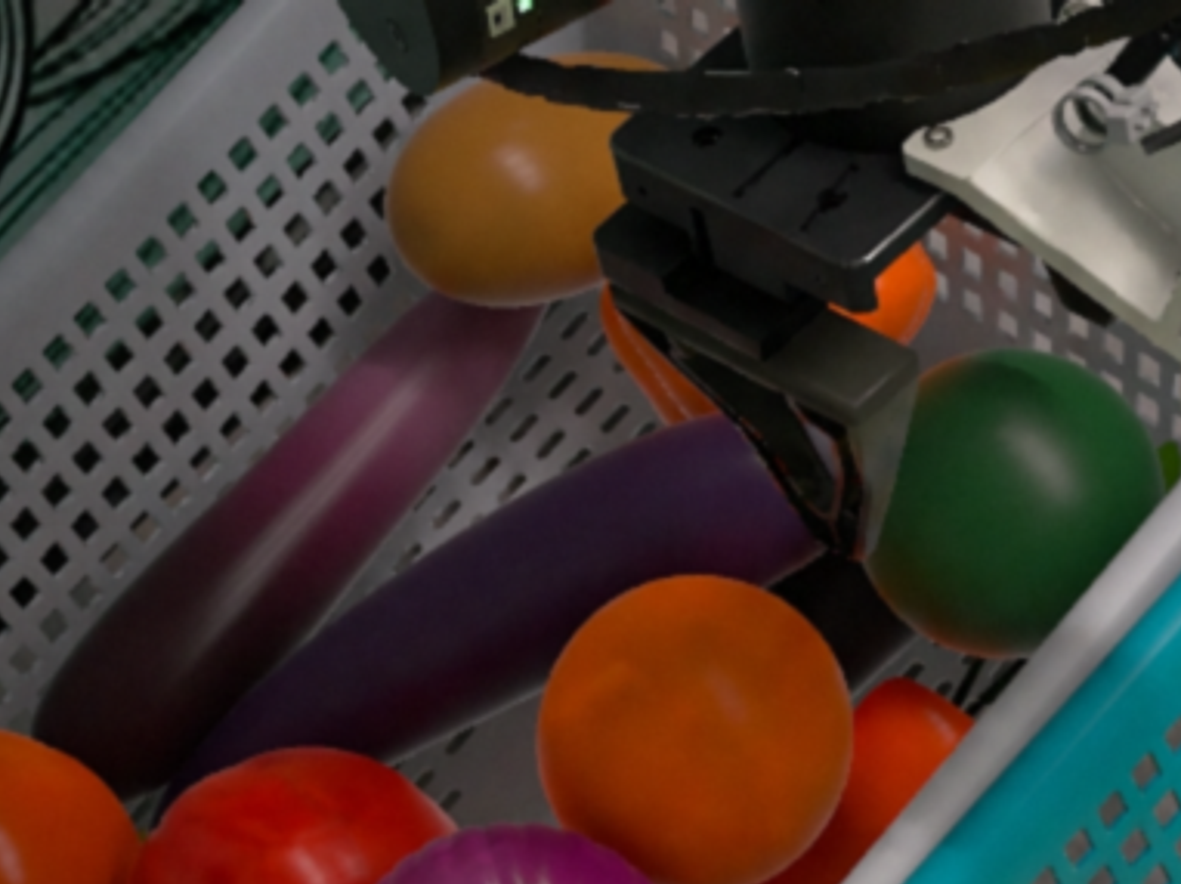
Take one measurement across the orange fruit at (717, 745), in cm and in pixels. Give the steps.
Real size ≈ 6.7 cm
Edge pixels: (569, 641), (826, 822)
Size in pixels = sqrt((826 - 569)^2 + (822 - 641)^2) = 314 px
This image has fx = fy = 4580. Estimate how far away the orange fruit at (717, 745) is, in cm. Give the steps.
Depth = focal length * real size / size in pixels = 4580 * 6.7 / 314 = 97.7 cm
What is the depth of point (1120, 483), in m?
0.964
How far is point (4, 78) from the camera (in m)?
1.123
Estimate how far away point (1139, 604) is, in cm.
92.4
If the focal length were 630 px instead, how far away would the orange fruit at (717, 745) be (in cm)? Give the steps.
Depth = focal length * real size / size in pixels = 630 * 6.7 / 314 = 13.4 cm
